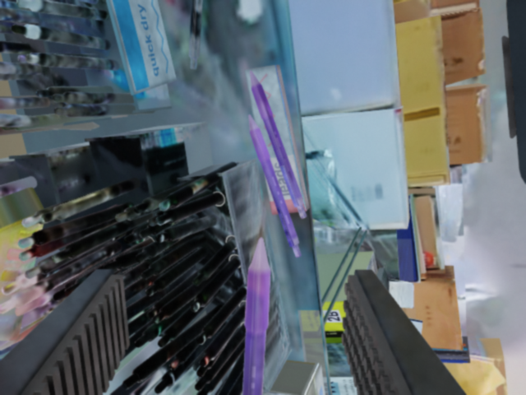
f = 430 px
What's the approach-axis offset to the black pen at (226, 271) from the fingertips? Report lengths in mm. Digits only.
214
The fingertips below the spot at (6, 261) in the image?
Yes
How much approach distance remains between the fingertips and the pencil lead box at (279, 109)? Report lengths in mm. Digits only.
292
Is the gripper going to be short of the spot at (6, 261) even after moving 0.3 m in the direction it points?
No
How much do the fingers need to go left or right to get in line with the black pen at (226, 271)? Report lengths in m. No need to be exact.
left: 0.02
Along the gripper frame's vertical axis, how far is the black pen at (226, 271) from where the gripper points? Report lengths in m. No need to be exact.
down: 0.09
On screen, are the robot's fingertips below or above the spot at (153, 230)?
Below
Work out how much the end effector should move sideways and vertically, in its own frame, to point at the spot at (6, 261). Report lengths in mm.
left: 166 / down: 59
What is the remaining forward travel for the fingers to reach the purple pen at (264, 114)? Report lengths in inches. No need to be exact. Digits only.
11
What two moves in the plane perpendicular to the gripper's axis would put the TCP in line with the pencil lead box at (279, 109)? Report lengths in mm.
right: 23 / up: 31
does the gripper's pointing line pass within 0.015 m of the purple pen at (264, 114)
No
